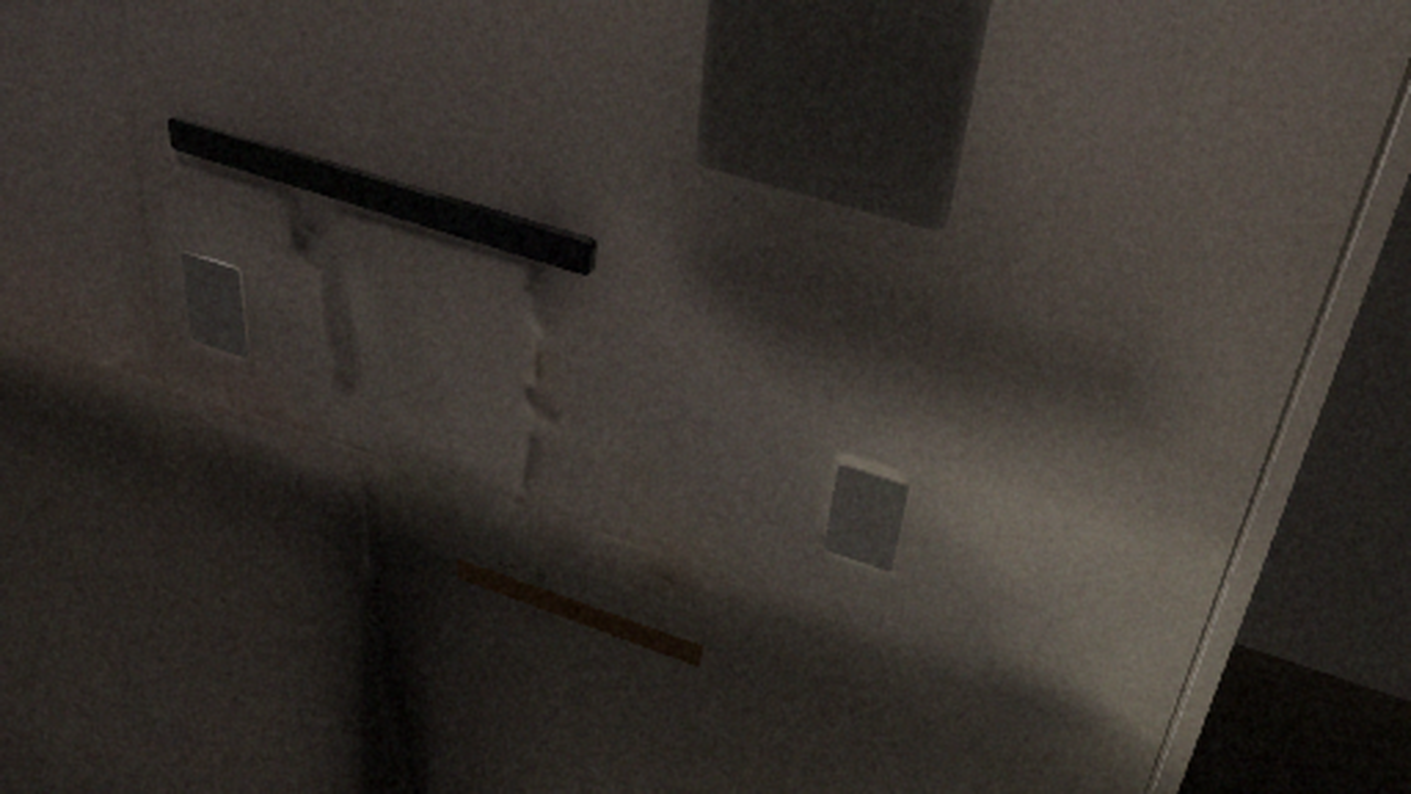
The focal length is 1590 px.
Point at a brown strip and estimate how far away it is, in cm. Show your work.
Pixel: (646, 632)
Edge pixels: (458, 569), (699, 656)
Size in pixels = √((699 - 458)² + (656 - 569)²) = 256 px
True size ≈ 31.8 cm
Distance from the camera = focal length · true size / size in pixels = 1590 · 31.8 / 256 = 197.5 cm
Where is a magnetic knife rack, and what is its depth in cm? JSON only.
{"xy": [356, 188], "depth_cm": 167.4}
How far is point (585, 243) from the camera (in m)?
1.59
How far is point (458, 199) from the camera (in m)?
1.64
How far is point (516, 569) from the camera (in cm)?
188.8
